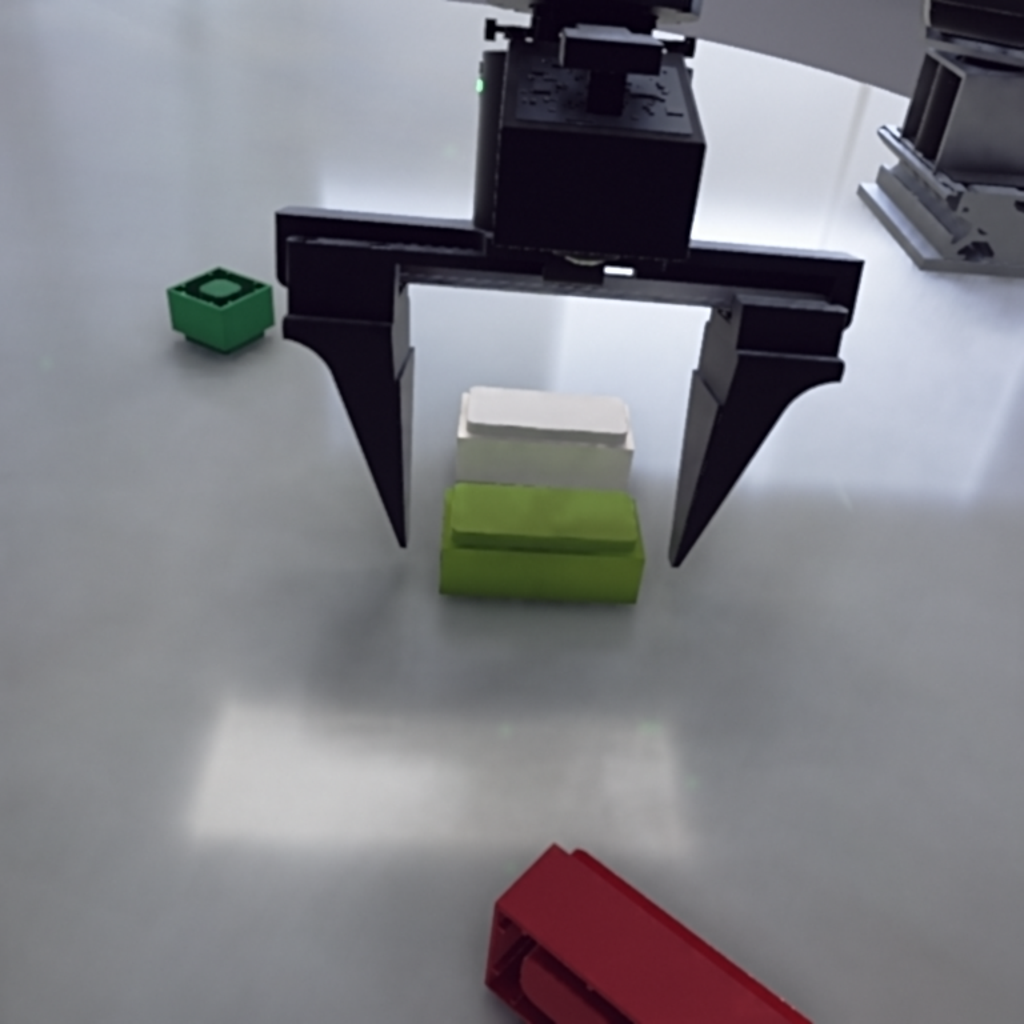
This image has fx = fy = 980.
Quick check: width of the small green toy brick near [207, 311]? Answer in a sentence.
My estimate is 4.6 cm.
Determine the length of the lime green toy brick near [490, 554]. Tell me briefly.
Approximately 6.3 cm.
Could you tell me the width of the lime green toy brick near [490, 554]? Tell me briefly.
Close to 3.7 cm.
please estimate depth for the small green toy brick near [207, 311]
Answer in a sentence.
It's 40.9 cm away.
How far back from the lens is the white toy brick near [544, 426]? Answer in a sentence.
That's 35.0 cm.
